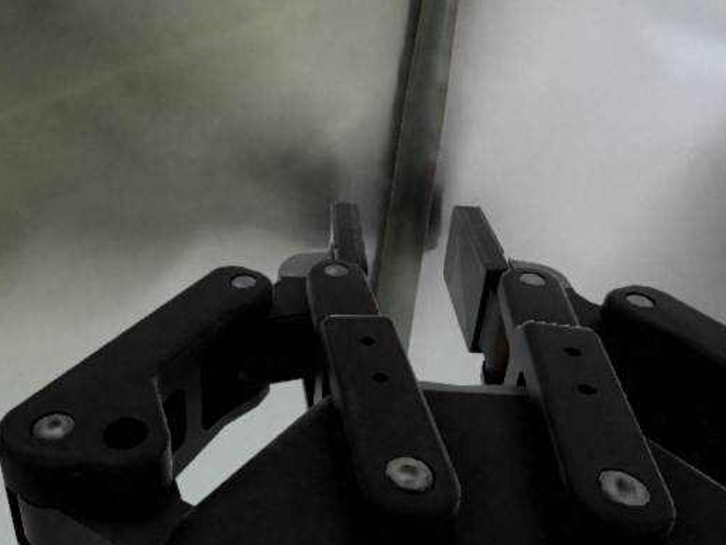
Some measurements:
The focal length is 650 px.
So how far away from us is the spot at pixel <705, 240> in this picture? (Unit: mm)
196 mm.
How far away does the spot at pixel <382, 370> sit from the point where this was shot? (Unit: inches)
3.8 in.
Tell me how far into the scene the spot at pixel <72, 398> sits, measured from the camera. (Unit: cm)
9.0 cm.
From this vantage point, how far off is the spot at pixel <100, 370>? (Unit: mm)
96 mm.
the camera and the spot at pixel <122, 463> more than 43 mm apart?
Yes.
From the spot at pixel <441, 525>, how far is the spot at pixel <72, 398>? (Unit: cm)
5.3 cm.
